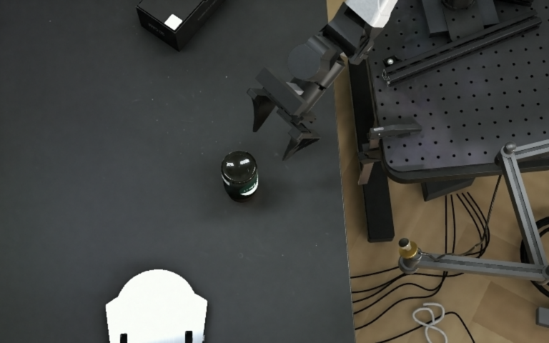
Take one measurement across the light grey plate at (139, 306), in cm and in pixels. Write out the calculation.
True span ~ 18.1 cm
Edge pixels: (105, 306), (208, 306)
Apparent span = 208 - 105 = 103 px
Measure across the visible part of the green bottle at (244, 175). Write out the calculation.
True span ~ 6.5 cm
Edge pixels: (221, 175), (258, 175)
Apparent span = 258 - 221 = 37 px
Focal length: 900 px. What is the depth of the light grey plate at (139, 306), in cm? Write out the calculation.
Depth = focal length * true span / apparent span = 900 * 18.1 / 103 = 158.2 cm
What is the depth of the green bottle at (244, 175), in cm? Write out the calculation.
Depth = focal length * true span / apparent span = 900 * 6.5 / 37 = 158.1 cm
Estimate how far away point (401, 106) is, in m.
1.736
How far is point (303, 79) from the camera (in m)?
1.426
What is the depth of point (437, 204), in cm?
244.3
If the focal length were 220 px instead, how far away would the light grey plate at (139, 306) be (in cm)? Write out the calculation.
Depth = focal length * true span / apparent span = 220 * 18.1 / 103 = 38.7 cm
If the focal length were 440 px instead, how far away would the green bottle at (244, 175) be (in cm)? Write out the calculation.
Depth = focal length * true span / apparent span = 440 * 6.5 / 37 = 77.3 cm
